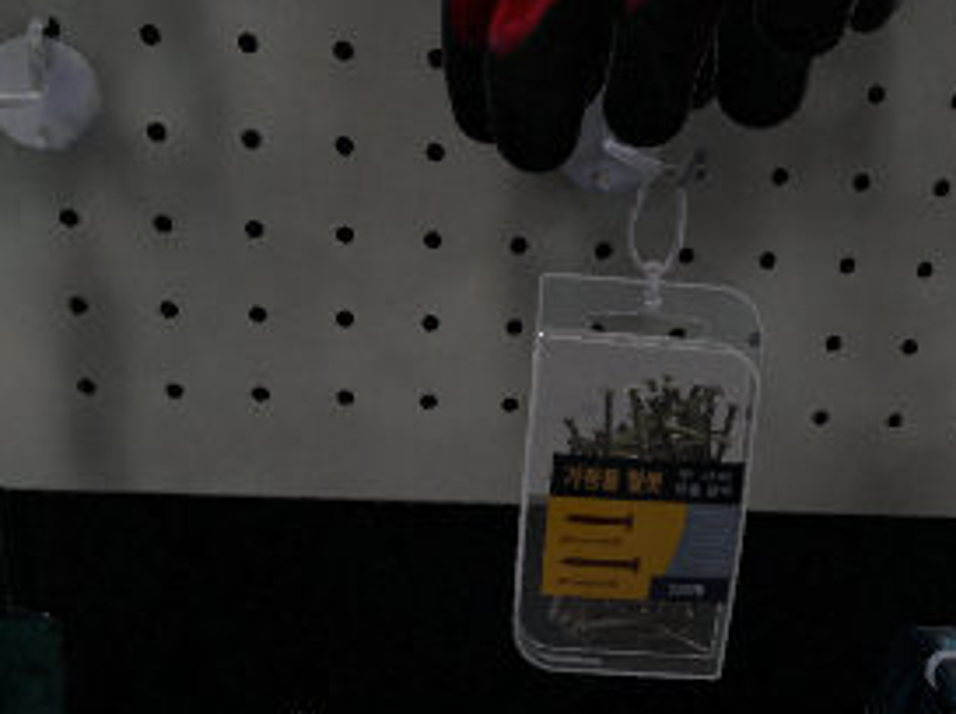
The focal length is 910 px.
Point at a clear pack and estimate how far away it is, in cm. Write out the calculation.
Position in the image: (611, 607)
Edges: (529, 410), (755, 432)
Span in the image = sqrt((755 - 529)^2 + (432 - 410)^2) = 227 px
True span: about 6.2 cm
Distance from the camera = focal length * true span / span in the image = 910 * 6.2 / 227 = 24.9 cm
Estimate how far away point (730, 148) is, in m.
0.305
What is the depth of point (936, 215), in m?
0.319
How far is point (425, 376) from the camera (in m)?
0.322
